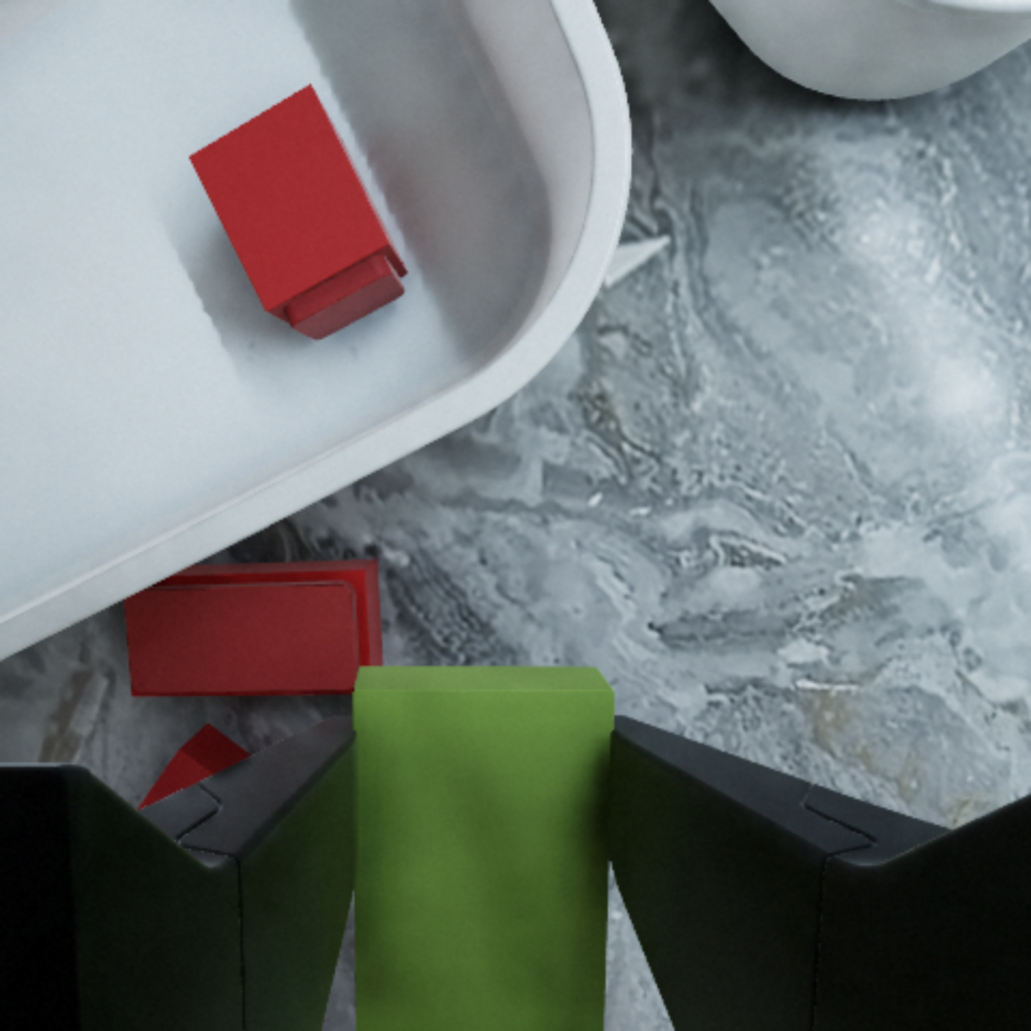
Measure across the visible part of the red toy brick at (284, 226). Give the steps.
Real span ≈ 3.2 cm
Endpoints: (236, 251), (366, 186)
Apparent span = sqrt((366 - 236)^2 + (251 - 186)^2) = 145 px
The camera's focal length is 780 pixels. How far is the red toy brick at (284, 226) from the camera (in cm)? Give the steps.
Distance from the camera = focal length * real span / apparent span = 780 * 3.2 / 145 = 17.2 cm
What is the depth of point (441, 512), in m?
0.210
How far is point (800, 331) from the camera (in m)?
0.195
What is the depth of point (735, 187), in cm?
19.4
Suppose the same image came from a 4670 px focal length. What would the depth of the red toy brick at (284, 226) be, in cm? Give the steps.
Distance from the camera = focal length * real span / apparent span = 4670 * 3.2 / 145 = 103.1 cm
